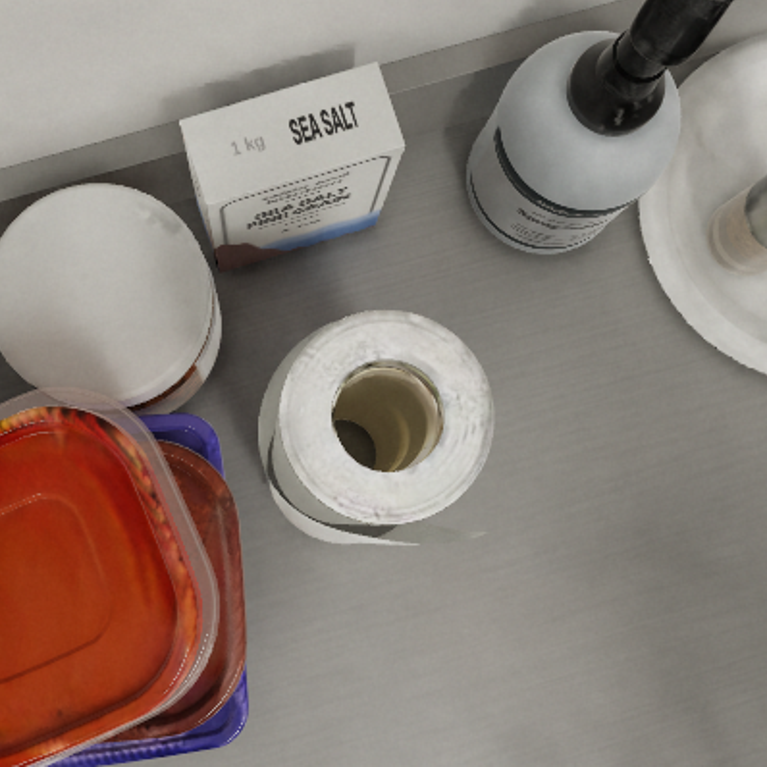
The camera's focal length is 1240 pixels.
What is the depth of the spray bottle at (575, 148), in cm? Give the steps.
Actual size ≈ 9.0 cm
Endpoints: (501, 96), (641, 195)
Size in pixels = √((641 − 501)² + (195 − 96)²) = 171 px
Depth = focal length × actual size / size in pixels = 1240 × 9.0 / 171 = 65.3 cm
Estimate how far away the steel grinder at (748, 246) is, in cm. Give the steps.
Actual size ≈ 4.7 cm
Endpoints: (722, 206), (765, 271)
Size in pixels = √((765 − 722)² + (271 − 206)²) = 78 px
Depth = focal length × actual size / size in pixels = 1240 × 4.7 / 78 = 74.7 cm
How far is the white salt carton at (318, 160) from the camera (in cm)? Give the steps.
Actual size ≈ 10.5 cm
Endpoints: (196, 197), (402, 135)
Size in pixels = √((402 − 196)² + (197 − 135)²) = 215 px
Depth = focal length × actual size / size in pixels = 1240 × 10.5 / 215 = 60.6 cm
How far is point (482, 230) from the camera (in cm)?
77.2
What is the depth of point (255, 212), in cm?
64.2
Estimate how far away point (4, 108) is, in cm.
58.8
